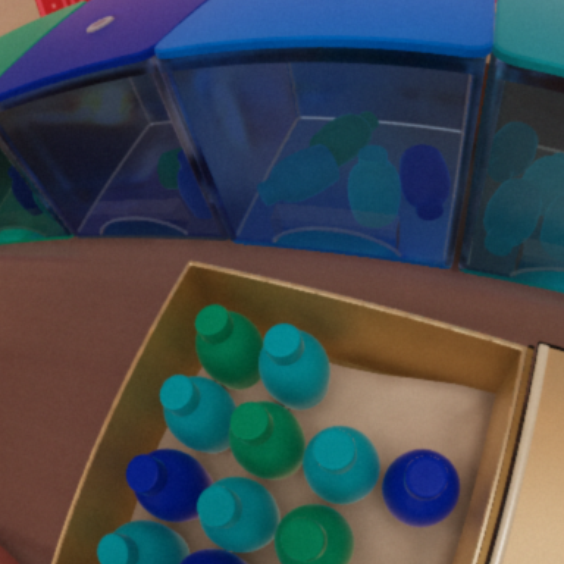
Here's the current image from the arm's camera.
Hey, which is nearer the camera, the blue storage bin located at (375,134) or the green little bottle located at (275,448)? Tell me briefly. I'd say the green little bottle.
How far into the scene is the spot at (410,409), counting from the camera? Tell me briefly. The camera is 17.0 centimeters from the spot at (410,409).
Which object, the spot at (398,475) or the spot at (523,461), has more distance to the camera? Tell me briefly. Probably the spot at (398,475).
